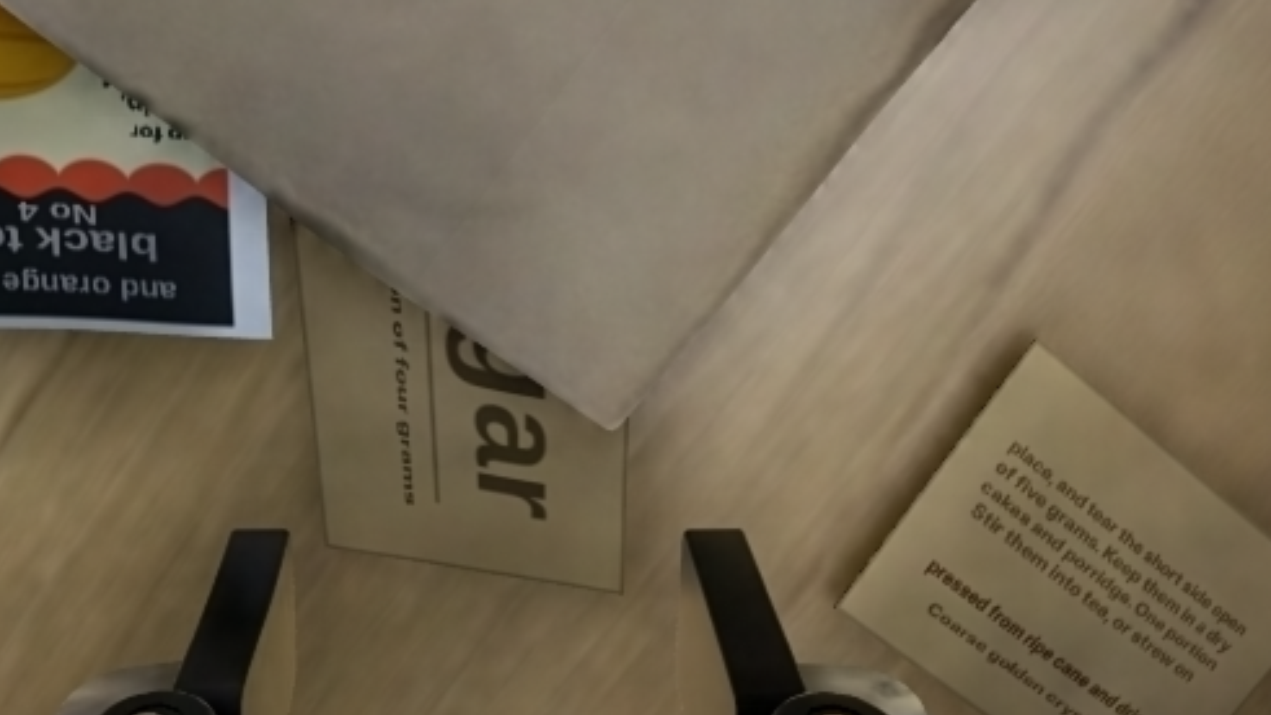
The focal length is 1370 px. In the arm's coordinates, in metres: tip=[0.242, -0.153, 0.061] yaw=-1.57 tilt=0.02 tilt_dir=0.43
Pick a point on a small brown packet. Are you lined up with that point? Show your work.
Small brown packet: at (1114, 633)
Spot straight below the gripper: (485, 508)
Gap right in the picture ≈ 0.091 m
Gap up in the picture ≈ -0.018 m
Picture right, in the arm's axes = (cos(yaw), sin(yaw)) = (cos(-1.57), sin(-1.57)) = (0.001, -1.000)
Picture up, in the arm's axes = (-sin(yaw), cos(yaw)) = (1.000, 0.001)
Move = gap right × picture right + gap up × picture up = 0.091 × (0.001, -1.000) + (-0.018) × (1.000, 0.001) = (-0.018, -0.091) m
Goal = tip + move = (0.242, -0.153) + (-0.018, -0.091) = (0.224, -0.244) m
Distance to move = √((-0.018)² + (-0.091)²) = 0.093 m
Lined up (within 0.02 m)? 0.093 ≥ 0.02, so no
